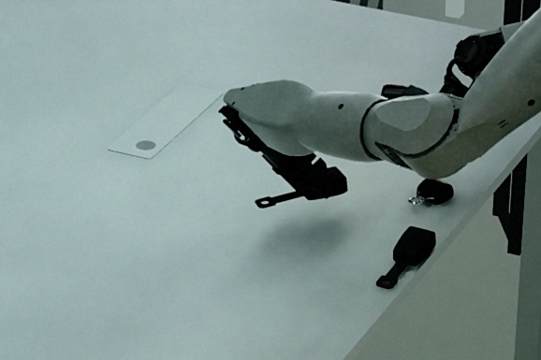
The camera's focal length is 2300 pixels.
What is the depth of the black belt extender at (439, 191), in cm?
397.8
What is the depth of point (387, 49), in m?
4.464
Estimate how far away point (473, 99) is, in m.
3.327
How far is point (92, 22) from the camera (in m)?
4.563
